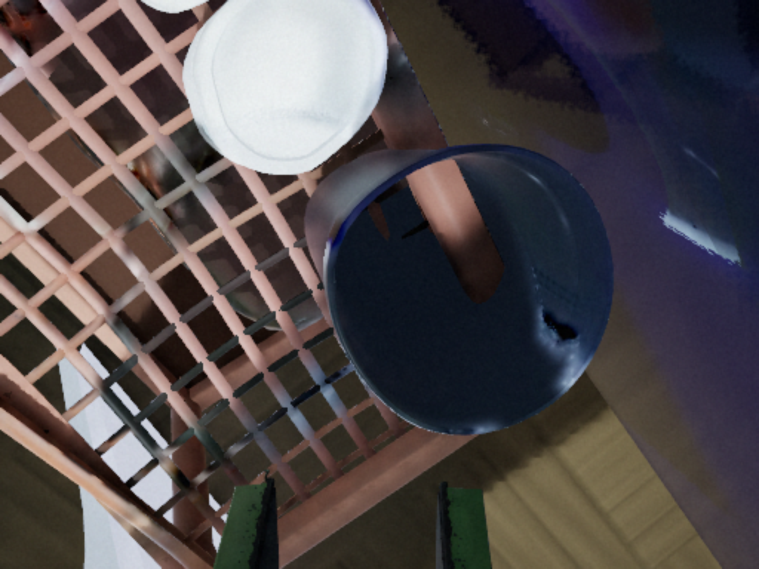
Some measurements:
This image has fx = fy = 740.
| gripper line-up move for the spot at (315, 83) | left by 18 mm; up by 79 mm |
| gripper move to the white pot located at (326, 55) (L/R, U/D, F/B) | left by 14 mm; up by 88 mm; forward by 113 mm |
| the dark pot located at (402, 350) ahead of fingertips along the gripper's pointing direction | 128 mm |
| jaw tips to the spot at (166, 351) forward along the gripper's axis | 279 mm |
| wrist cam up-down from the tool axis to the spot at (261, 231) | up by 17 mm |
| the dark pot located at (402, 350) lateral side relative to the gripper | right |
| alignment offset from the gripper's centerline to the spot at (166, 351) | left by 130 mm; down by 93 mm |
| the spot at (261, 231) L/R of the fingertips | left |
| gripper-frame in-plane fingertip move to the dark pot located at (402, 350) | right by 11 mm; down by 20 mm |
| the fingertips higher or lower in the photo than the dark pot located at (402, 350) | lower |
